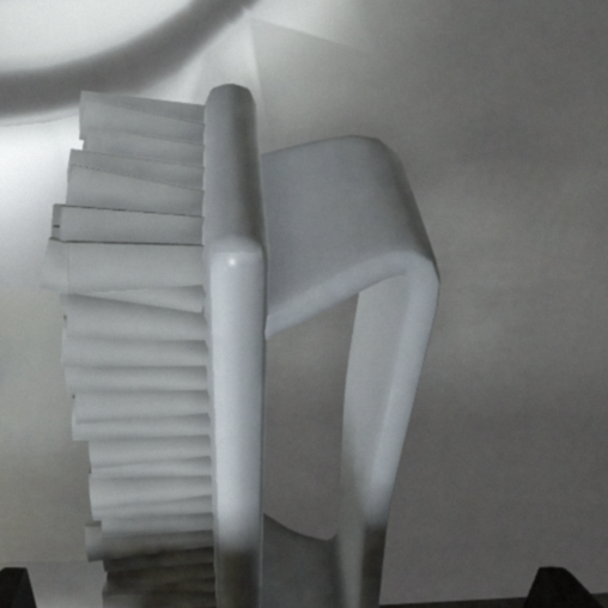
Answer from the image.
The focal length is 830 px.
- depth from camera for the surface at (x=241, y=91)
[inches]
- 3.7 in
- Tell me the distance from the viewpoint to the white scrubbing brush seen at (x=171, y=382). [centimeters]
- 8.2 cm
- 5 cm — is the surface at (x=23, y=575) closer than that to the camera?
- No
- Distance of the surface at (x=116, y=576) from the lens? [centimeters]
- 10.1 cm
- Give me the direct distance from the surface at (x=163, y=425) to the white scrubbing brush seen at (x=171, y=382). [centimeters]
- 0.6 cm
